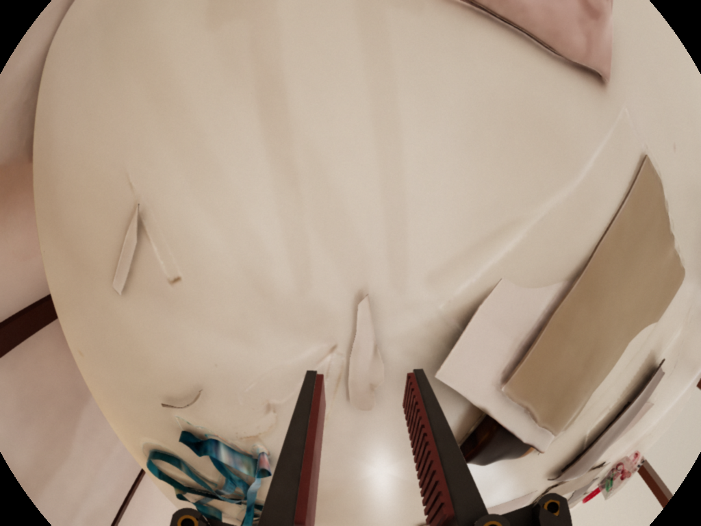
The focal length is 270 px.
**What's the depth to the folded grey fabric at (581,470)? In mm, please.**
195 millimeters

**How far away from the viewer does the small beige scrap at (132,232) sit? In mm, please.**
119 millimeters

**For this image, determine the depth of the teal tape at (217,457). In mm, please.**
158 millimeters

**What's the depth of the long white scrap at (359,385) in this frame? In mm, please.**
147 millimeters

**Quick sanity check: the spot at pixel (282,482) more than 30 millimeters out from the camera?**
yep

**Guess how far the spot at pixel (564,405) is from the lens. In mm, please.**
144 millimeters

